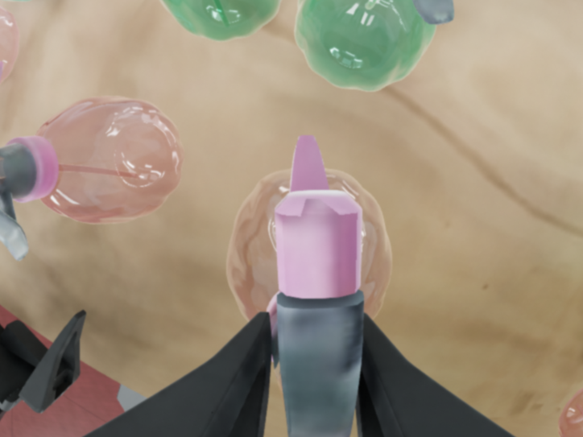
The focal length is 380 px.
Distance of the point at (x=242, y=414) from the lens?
3.5 inches

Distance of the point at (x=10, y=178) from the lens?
5.1 inches

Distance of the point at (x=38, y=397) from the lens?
7.9 inches

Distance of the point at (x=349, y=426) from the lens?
2.9 inches

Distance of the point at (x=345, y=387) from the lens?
2.5 inches

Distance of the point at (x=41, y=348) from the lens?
10.1 inches

